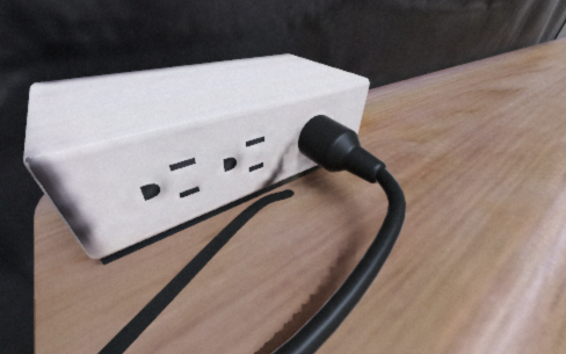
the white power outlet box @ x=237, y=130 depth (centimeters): 9.5
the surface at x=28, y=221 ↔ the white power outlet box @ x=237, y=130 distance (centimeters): 14.5
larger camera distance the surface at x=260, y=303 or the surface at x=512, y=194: surface at x=512, y=194
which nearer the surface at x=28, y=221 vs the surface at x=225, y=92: surface at x=225, y=92
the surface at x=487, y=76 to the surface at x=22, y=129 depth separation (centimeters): 21.2
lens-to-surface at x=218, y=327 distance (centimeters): 7.8
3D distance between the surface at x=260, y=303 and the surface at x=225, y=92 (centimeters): 8.1
